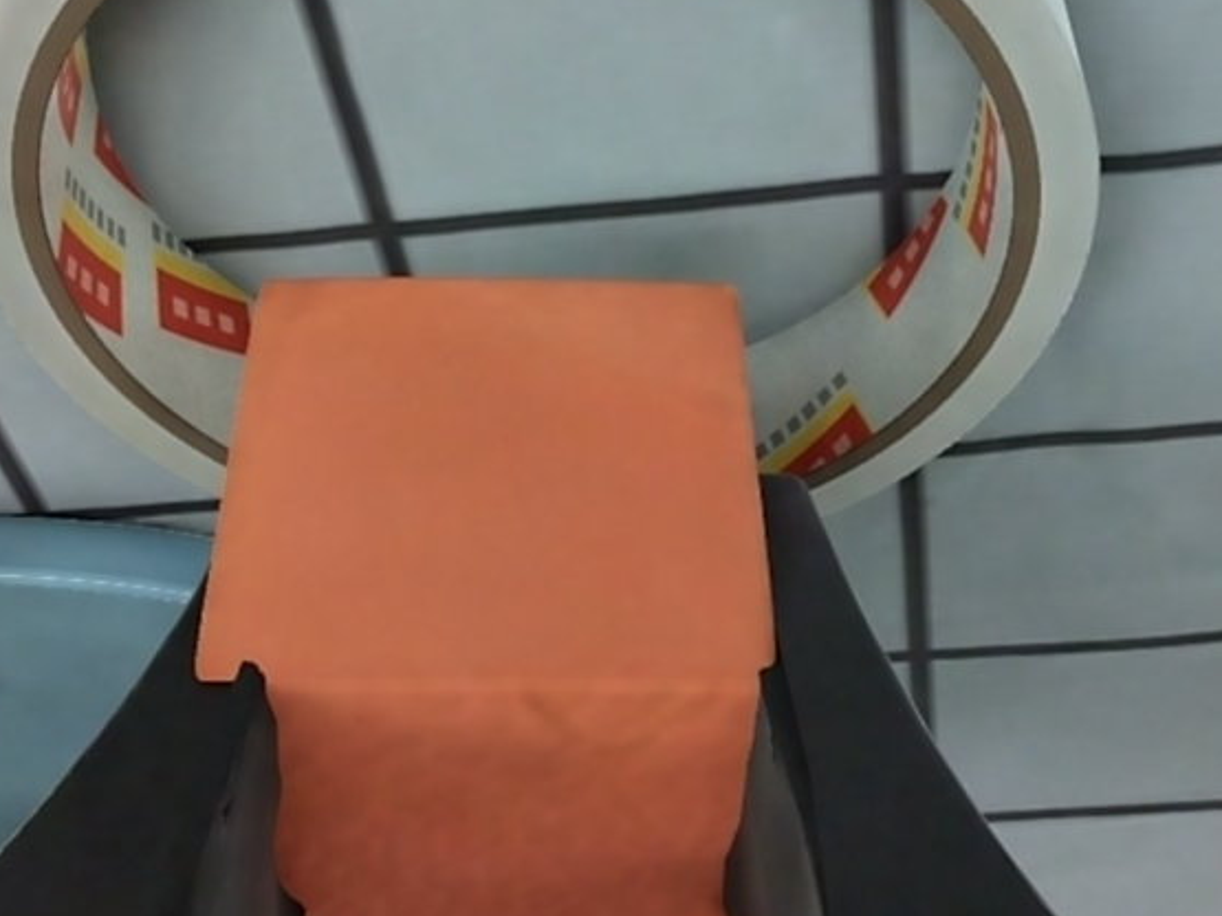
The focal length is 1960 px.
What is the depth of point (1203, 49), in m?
0.165
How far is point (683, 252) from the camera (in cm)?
18.4
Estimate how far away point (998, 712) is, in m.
0.239
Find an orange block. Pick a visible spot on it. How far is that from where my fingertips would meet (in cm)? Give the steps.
Where the fingertips would meet: pixel (505, 605), depth ~ 14.2 cm
Orange block: pixel (540, 516), depth ~ 12.4 cm
Forward = object depth - fingertip depth = 12.4 - 14.2 = -1.8 cm
Right of the fingertips ~ 0.3 cm
Down from the fingertips ~ -0.9 cm
Straight-line distance = sqrt(forward**2 + right**2 + down**2) = sqrt((-1.8)**2 + 0.3**2 + (-0.9)**2) = 2.0 cm
